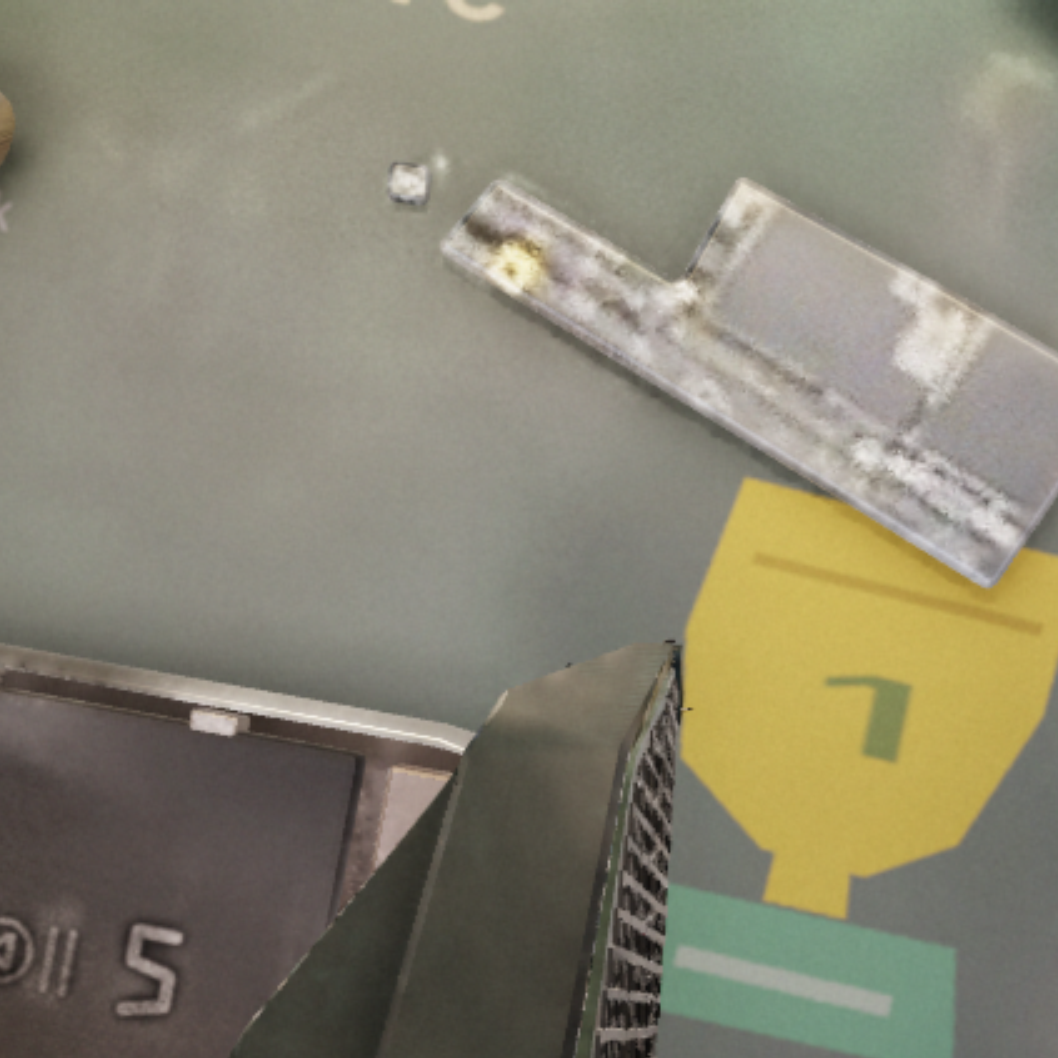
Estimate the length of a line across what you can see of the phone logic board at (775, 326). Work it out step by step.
Actual size ≈ 2.4 cm
Edges: (717, 422), (837, 227)
Apparent size = √((837 − 717)² + (422 − 227)²) = 229 px
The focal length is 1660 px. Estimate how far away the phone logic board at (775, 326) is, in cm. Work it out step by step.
Distance from the camera = focal length × actual size / apparent size = 1660 × 2.4 / 229 = 17.4 cm
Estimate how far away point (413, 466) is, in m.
0.176
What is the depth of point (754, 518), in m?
0.175
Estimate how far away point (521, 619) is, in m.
0.175
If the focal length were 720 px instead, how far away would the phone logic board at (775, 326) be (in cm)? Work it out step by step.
Distance from the camera = focal length × actual size / apparent size = 720 × 2.4 / 229 = 7.5 cm
